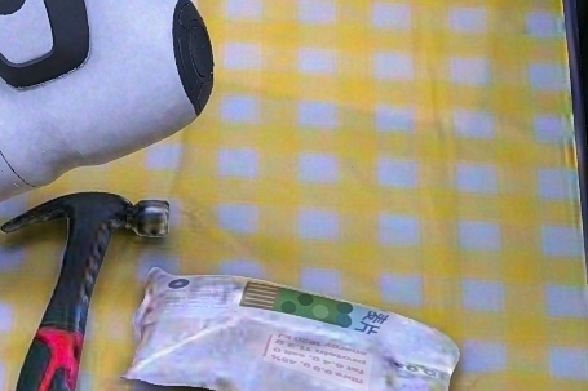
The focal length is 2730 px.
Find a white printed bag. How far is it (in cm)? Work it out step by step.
Position in the image: (310, 364)
Edges: (134, 315), (448, 387)
Size in pixels = √((448 − 134)² + (387 − 315)²) = 322 px
Actual size ≈ 21.3 cm
Depth = focal length × actual size ÷ size in pixels = 2730 × 21.3 ÷ 322 = 180.6 cm
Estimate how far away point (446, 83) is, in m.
2.009
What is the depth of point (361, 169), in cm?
194.4
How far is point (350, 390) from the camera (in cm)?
177.5
